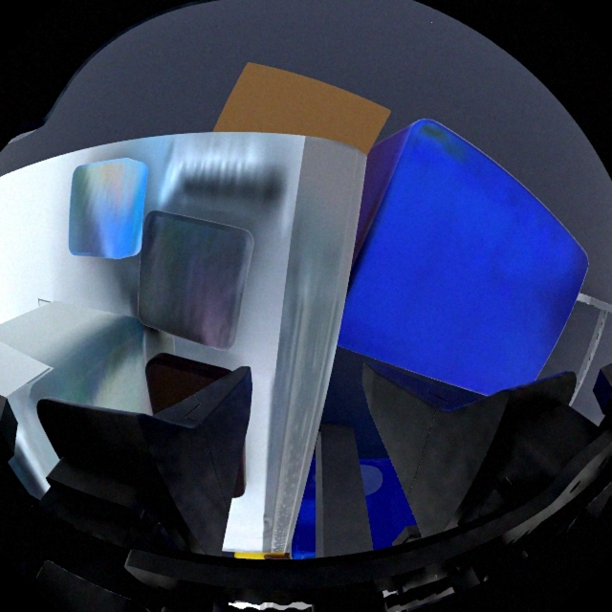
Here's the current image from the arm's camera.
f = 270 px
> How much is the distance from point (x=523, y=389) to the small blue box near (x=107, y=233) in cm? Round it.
21 centimeters
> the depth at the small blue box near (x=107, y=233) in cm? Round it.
14 centimeters
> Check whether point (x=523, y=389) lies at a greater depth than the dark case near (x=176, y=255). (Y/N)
N
